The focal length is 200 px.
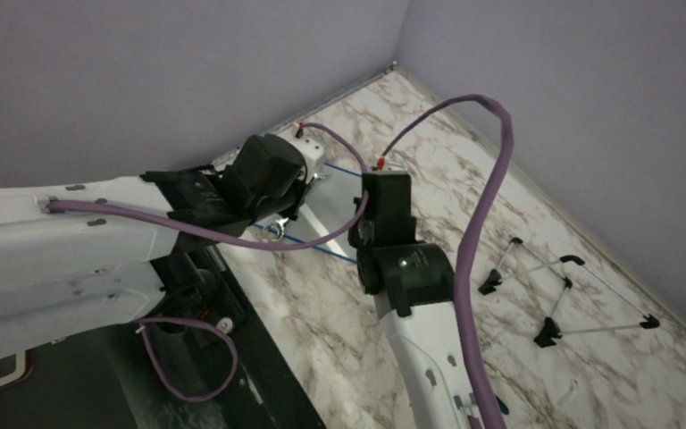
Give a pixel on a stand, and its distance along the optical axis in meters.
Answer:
(495, 277), 0.425 meters

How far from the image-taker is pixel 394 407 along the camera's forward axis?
365 millimetres

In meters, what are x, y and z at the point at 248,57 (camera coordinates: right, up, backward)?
(-0.191, 0.318, -0.403)

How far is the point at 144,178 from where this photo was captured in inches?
7.03

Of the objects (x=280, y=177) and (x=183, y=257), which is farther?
(x=183, y=257)

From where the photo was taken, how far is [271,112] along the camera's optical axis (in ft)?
1.757

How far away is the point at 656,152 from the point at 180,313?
0.864 meters

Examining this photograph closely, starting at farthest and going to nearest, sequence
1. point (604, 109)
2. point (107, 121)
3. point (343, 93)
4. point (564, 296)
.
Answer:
point (343, 93)
point (564, 296)
point (604, 109)
point (107, 121)

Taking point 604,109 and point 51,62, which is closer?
point 51,62

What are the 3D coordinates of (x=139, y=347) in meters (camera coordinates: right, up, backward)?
(-0.374, -0.244, -0.365)

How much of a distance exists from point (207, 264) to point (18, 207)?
0.309 m

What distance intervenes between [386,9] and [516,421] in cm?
95.6

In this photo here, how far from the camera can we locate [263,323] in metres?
0.392

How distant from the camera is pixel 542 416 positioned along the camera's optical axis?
0.376 metres

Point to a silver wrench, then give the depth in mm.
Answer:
(280,226), 439 mm

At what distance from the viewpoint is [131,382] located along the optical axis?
13.72 inches

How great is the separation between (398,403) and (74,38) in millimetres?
745

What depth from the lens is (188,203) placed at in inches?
7.51

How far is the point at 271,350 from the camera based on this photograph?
0.377m
